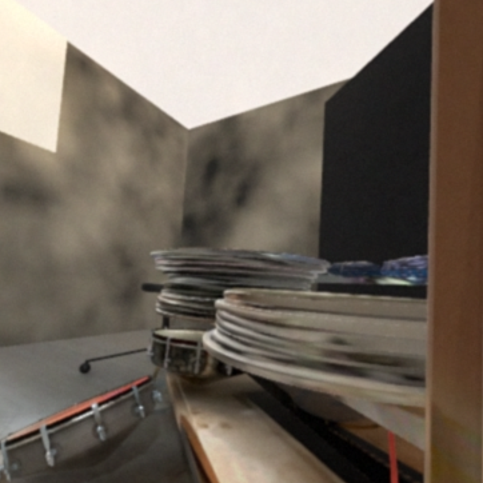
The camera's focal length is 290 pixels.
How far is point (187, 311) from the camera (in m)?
0.62
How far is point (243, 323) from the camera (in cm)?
29.4
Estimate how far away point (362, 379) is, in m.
0.23
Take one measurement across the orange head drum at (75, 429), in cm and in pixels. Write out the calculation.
Physical size ~ 17.8 cm
Endpoints: (66, 408), (92, 468)
Size in the image = sqrt((92 - 66)**2 + (468 - 408)**2) = 65 px
